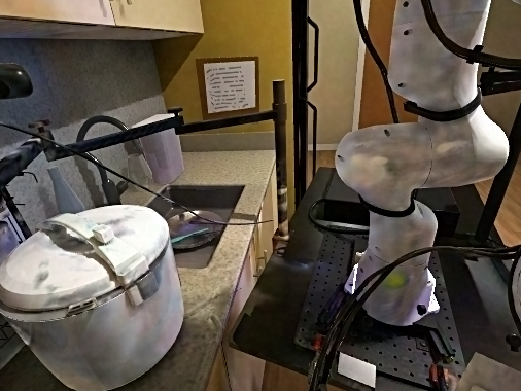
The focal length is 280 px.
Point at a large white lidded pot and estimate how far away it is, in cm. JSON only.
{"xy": [122, 315], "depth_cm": 42.1}
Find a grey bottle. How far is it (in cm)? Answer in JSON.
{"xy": [71, 202], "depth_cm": 84.1}
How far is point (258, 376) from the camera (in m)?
1.143
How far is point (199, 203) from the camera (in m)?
1.292
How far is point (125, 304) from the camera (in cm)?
41.8
